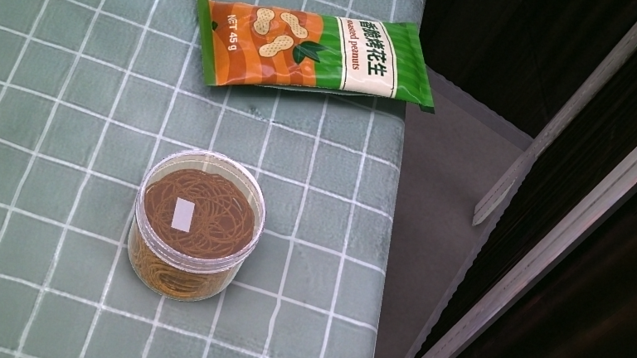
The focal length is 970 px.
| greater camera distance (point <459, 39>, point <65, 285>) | point <459, 39> |
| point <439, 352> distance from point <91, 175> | 49.8 centimeters |
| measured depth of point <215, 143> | 74.4 centimeters |
